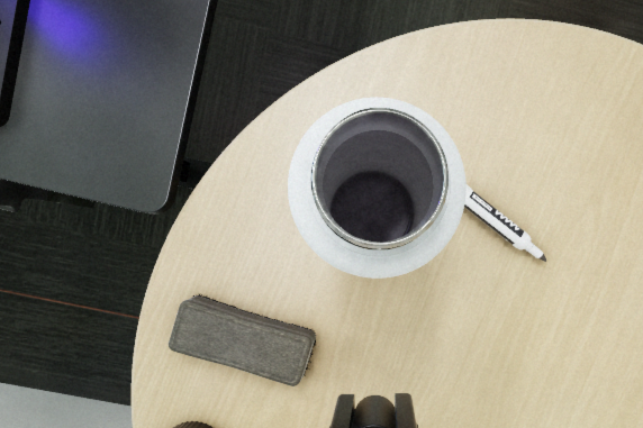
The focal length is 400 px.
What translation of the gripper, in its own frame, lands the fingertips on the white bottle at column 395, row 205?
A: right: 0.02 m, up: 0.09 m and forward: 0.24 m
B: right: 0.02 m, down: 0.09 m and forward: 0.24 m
A
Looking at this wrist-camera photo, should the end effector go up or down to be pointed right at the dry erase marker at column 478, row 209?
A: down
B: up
B
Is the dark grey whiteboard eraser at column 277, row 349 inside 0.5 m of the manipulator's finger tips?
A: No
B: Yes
B
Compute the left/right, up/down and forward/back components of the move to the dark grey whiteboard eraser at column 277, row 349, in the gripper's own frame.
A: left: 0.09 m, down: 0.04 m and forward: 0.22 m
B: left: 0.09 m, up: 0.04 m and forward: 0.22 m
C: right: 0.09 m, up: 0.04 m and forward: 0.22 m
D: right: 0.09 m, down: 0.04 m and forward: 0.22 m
A
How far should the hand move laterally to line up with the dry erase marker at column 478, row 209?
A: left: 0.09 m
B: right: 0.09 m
B
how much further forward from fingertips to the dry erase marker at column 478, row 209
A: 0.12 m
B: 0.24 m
B
